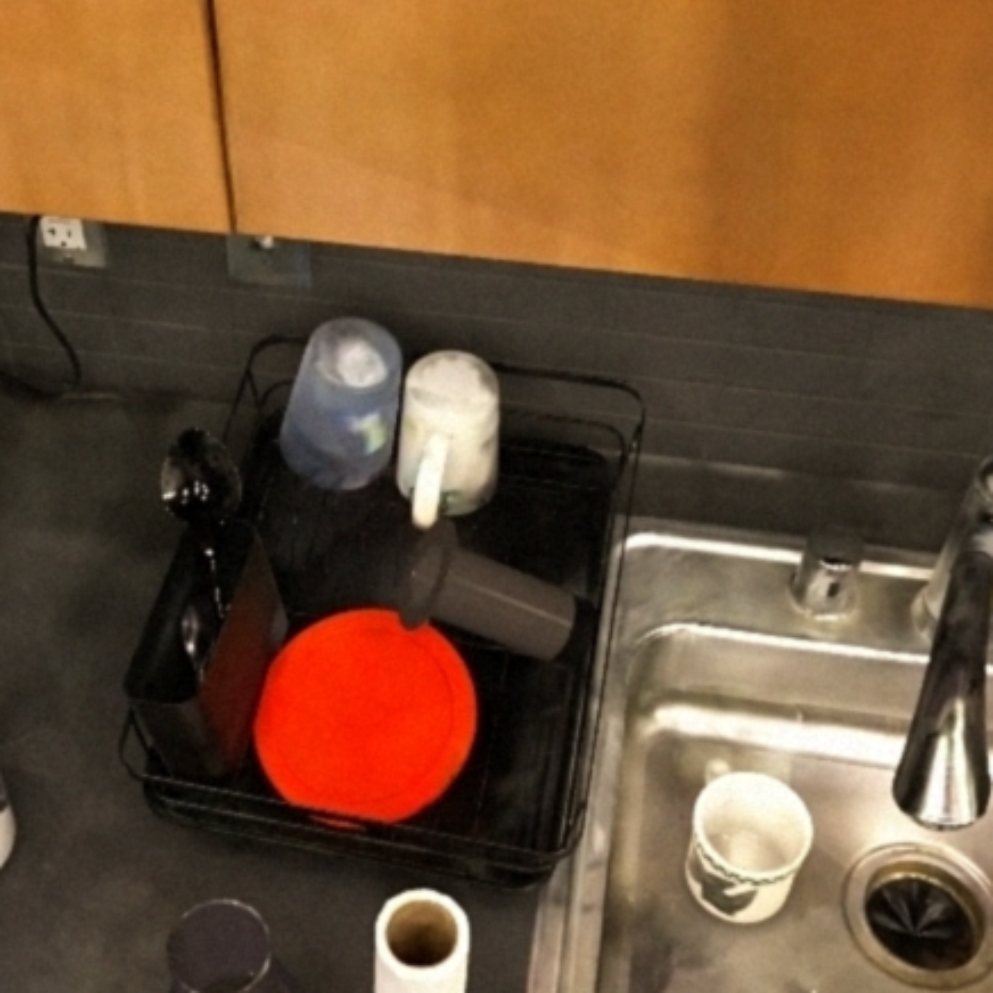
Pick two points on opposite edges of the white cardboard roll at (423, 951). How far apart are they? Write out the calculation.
True size: about 5.0 cm
Edge pixels: (376, 950), (466, 952)
Size in pixels = sqrt((466 - 376)^2 + (952 - 950)^2) = 90 px
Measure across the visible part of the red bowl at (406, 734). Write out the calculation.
True size: about 15.5 cm
Edge pixels: (261, 691), (473, 733)
Size in pixels = sqrt((473 - 261)^2 + (733 - 691)^2) = 216 px
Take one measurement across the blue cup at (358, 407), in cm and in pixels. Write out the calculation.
True size: about 8.0 cm
Edge pixels: (293, 389), (395, 418)
Size in pixels = sqrt((395 - 293)^2 + (418 - 389)^2) = 106 px
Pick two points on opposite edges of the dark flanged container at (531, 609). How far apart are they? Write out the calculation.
True size: about 13.7 cm
Edge pixels: (405, 569), (596, 616)
Size in pixels = sqrt((596 - 405)^2 + (616 - 569)^2) = 197 px
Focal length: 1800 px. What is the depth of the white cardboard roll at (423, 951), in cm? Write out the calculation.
Distance from the camera = focal length * true size / size in pixels = 1800 * 5.0 / 90 = 100.0 cm
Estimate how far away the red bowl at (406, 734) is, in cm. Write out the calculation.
Distance from the camera = focal length * true size / size in pixels = 1800 * 15.5 / 216 = 129.2 cm
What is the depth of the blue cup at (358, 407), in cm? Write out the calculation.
Distance from the camera = focal length * true size / size in pixels = 1800 * 8.0 / 106 = 135.8 cm
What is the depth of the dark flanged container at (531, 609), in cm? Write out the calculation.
Distance from the camera = focal length * true size / size in pixels = 1800 * 13.7 / 197 = 125.2 cm
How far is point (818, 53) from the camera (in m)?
0.785
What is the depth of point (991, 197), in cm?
82.3
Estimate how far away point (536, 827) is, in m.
1.233
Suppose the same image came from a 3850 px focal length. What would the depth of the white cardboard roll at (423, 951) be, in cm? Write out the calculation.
Distance from the camera = focal length * true size / size in pixels = 3850 * 5.0 / 90 = 213.9 cm
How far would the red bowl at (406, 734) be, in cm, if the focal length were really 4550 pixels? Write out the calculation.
Distance from the camera = focal length * true size / size in pixels = 4550 * 15.5 / 216 = 326.5 cm
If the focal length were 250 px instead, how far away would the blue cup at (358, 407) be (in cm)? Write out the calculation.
Distance from the camera = focal length * true size / size in pixels = 250 * 8.0 / 106 = 18.9 cm
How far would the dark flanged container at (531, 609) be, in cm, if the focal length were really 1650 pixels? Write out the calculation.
Distance from the camera = focal length * true size / size in pixels = 1650 * 13.7 / 197 = 114.7 cm
